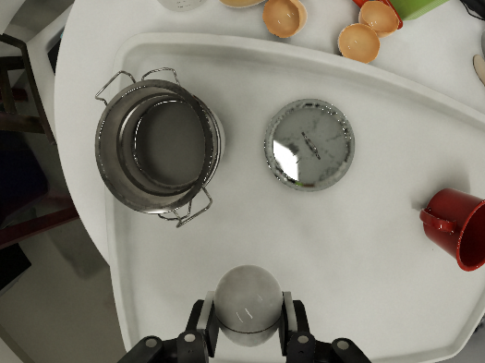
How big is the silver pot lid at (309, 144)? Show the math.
Real size: about 9.9 cm
Endpoints: (309, 99), (309, 191)
Size in the image = 191 - 99 = 92 px
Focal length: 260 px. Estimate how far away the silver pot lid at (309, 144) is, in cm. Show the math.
Distance from the camera = focal length * real size / size in the image = 260 * 9.9 / 92 = 28.0 cm
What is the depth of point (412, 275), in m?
0.32
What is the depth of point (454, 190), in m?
0.27
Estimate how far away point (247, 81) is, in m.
0.25
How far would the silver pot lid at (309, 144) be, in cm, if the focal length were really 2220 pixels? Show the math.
Distance from the camera = focal length * real size / size in the image = 2220 * 9.9 / 92 = 238.9 cm
